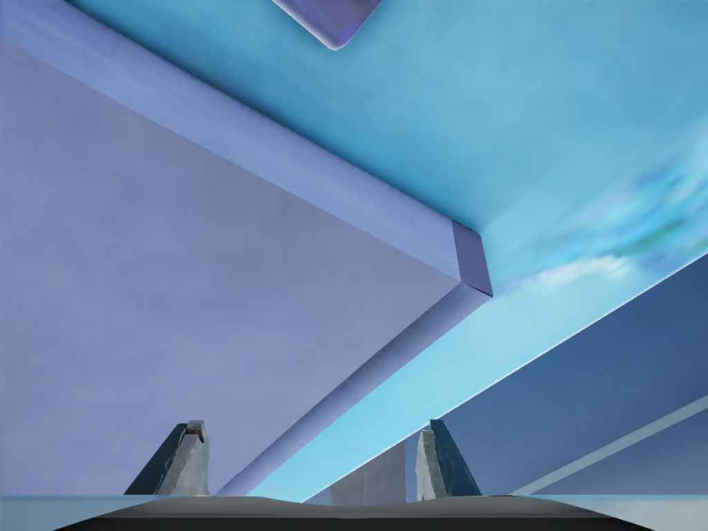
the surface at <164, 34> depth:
0.150 m
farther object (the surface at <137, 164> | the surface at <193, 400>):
the surface at <193, 400>
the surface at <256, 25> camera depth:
0.147 m
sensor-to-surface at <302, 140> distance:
0.163 m
